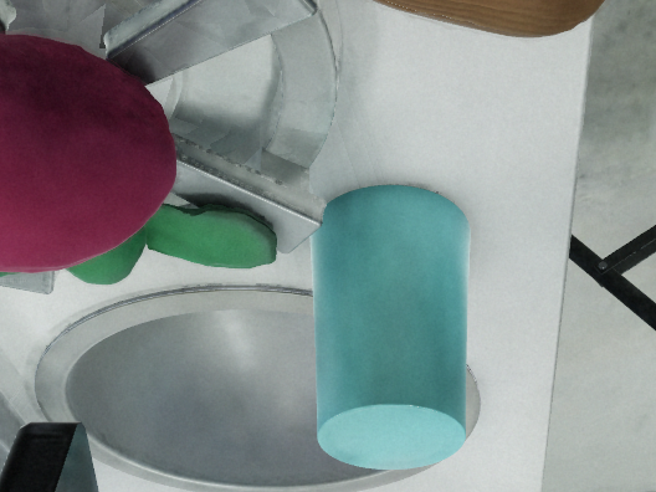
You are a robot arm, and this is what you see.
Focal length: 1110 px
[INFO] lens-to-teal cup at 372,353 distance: 11 inches.
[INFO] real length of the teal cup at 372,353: 3 inches.
